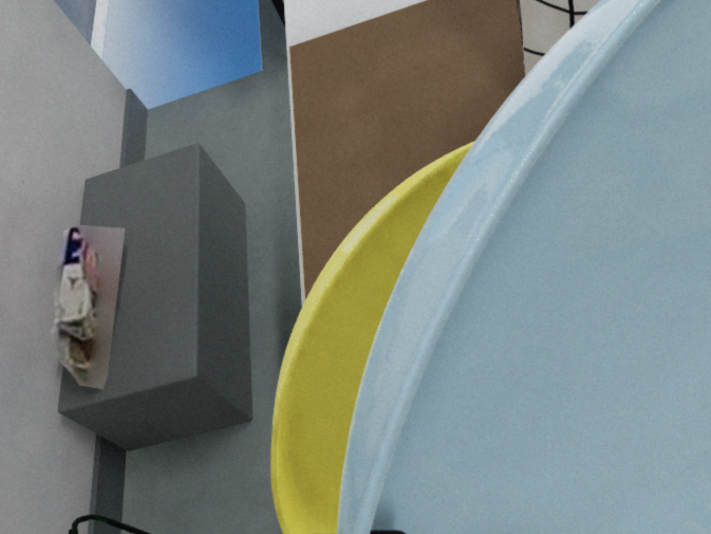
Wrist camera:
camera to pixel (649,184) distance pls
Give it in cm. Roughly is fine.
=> roughly 11 cm
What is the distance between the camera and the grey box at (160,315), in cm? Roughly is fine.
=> roughly 125 cm
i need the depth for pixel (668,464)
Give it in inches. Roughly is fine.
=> roughly 6 in
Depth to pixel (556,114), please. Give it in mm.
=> roughly 71 mm
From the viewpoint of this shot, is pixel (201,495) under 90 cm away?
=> no
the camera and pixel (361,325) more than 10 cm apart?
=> yes
